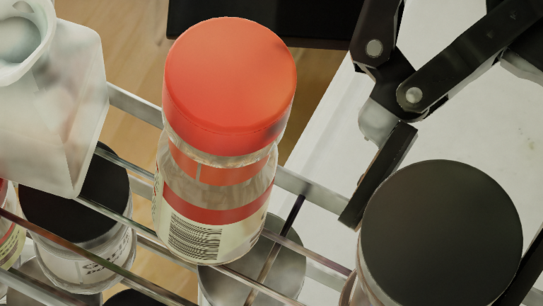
What distance separates the red lidded spice bottle at 202,186 from the spot at pixel 334,128?
[A] 1.60m
[B] 0.81m
=> B
How far back from the lens is the spot at pixel 445,299?
[A] 0.57m
[B] 0.27m
[C] 0.13m
=> A
camera to the red lidded spice bottle at 202,186 distance pls
[A] 0.40m
[B] 0.67m
=> B
